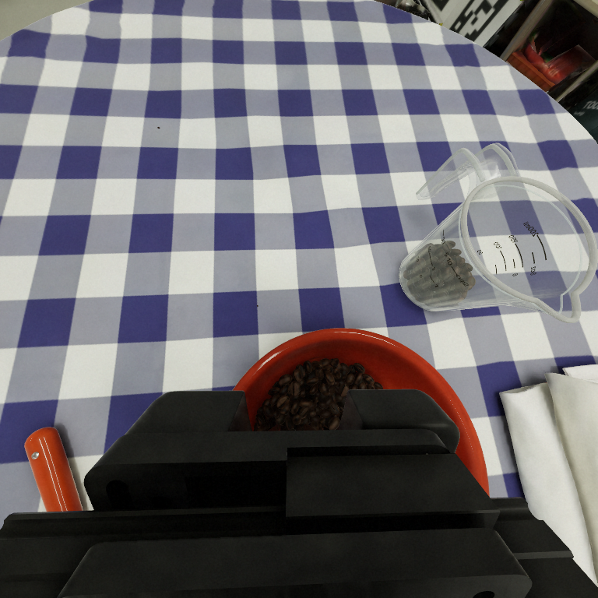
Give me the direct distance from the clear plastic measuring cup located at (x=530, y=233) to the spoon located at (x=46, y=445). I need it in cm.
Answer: I get 38.9 centimetres.
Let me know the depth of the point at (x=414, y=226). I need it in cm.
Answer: 21.3 centimetres or so.
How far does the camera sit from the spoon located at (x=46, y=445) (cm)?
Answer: About 14.4 centimetres.
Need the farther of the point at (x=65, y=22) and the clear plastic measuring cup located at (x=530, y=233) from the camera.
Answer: The point at (x=65, y=22) is more distant.
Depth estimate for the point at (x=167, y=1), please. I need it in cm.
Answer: The depth is 27.7 centimetres.
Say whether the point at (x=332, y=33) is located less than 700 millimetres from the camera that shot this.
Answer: Yes.
